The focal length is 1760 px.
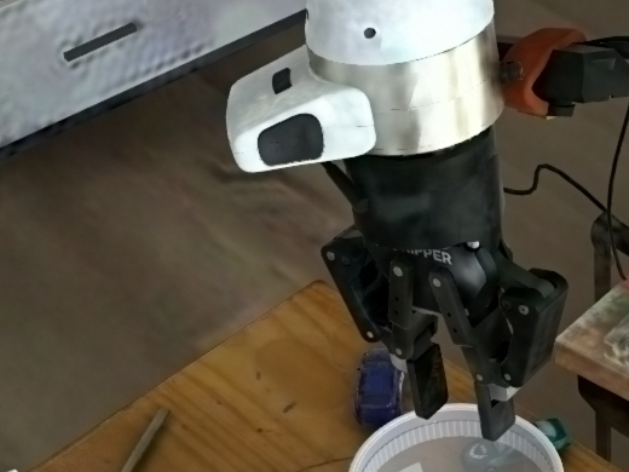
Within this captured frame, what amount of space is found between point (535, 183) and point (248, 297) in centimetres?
106.9

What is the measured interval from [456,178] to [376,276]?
122 mm

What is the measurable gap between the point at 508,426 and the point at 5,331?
6.392ft

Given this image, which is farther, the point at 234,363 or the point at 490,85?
the point at 234,363

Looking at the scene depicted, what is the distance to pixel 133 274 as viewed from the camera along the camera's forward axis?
2848 millimetres

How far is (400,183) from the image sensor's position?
2.701 feet

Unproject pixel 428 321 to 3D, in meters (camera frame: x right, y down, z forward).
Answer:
(0.059, 0.044, 0.919)

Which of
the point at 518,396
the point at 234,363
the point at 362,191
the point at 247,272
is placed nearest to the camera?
the point at 362,191

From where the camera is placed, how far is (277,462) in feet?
3.823

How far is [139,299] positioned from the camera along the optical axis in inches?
110.05

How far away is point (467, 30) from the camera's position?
31.09 inches

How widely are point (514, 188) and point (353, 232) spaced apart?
2011mm

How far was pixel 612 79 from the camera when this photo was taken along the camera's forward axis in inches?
33.92

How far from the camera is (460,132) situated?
80.6 cm

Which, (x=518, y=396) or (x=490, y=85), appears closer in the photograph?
(x=490, y=85)

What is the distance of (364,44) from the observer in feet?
2.574

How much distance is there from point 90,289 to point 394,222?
6.679 ft

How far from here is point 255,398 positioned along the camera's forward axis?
121.6 centimetres

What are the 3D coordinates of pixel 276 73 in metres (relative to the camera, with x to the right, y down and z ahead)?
(-0.018, -0.077, 0.839)

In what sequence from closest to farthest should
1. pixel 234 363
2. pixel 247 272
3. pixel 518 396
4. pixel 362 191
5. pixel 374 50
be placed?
1. pixel 374 50
2. pixel 362 191
3. pixel 234 363
4. pixel 518 396
5. pixel 247 272

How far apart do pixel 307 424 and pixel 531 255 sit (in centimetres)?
161.5

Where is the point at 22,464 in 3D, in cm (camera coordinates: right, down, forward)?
(-42.3, 33.0, 253.4)

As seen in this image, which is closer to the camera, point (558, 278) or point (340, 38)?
point (340, 38)
